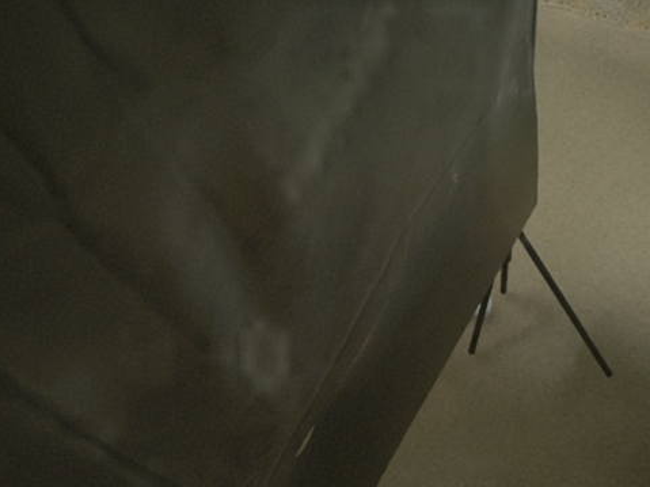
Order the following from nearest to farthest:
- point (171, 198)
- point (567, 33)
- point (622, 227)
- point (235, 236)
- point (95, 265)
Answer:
point (95, 265)
point (171, 198)
point (235, 236)
point (622, 227)
point (567, 33)

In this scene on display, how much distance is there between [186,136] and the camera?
559 mm

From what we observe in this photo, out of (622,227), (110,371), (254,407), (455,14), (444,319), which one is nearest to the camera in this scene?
(110,371)

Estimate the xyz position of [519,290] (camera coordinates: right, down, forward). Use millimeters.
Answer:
(470, 115, 2002)

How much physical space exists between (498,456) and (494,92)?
3.211 ft

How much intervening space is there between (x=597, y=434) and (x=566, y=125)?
82.9 centimetres

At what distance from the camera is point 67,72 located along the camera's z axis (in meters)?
0.435

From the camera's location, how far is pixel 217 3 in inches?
20.88

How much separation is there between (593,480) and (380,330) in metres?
0.910

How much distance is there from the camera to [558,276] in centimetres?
200.2

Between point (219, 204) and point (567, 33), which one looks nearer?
point (219, 204)

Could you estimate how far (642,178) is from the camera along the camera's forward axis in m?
2.083

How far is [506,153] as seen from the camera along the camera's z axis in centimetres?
132.5

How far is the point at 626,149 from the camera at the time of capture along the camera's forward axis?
83.80 inches

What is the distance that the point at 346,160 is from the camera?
2.683 feet

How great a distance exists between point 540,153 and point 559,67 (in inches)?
11.48

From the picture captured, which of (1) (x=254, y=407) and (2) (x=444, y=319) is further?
(2) (x=444, y=319)

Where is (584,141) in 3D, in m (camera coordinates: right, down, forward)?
(0.679, -0.267, 2.162)

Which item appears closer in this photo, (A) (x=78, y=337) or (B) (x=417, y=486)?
(A) (x=78, y=337)

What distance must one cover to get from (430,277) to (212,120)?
0.711 metres

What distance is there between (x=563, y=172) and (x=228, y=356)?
1.585m

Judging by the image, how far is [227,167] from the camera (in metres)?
0.618

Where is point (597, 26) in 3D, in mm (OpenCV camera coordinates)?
(770, -613, 2327)
